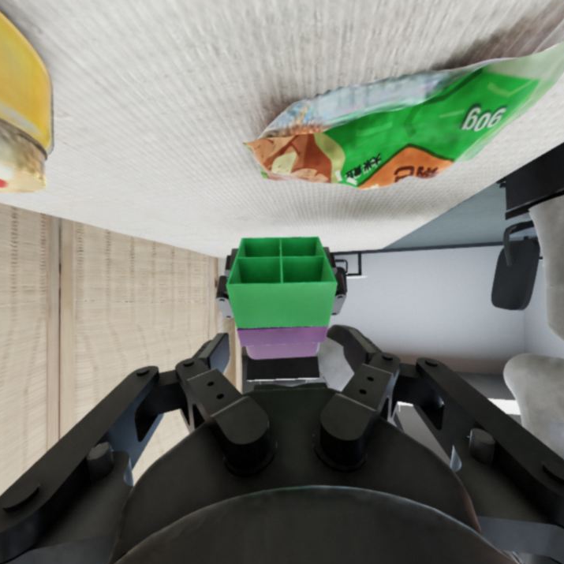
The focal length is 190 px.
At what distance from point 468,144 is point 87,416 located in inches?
9.66

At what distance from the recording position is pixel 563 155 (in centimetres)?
28.7

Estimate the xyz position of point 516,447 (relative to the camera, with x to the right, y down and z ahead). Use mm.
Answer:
(64, 45, 51)

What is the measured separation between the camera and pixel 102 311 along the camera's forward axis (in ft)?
2.194

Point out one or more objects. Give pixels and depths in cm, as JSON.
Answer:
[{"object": "purple brick", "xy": [305, 340], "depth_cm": 14.0}]

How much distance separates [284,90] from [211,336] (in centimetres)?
93.5

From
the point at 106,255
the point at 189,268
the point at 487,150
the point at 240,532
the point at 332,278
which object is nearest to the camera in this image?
the point at 240,532

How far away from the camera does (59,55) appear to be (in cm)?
11.7

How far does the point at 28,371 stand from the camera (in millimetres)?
524

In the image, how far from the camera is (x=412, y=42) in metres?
0.109

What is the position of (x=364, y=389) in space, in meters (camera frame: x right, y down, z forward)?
(0.030, 0.039, 0.068)

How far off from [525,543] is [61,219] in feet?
3.129

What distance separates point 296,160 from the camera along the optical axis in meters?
0.153

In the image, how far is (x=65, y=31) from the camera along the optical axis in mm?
106

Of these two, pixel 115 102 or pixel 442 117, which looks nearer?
pixel 442 117

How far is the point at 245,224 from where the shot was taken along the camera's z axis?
43.2cm

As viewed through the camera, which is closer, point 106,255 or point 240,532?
point 240,532

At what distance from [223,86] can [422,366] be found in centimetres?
20.9
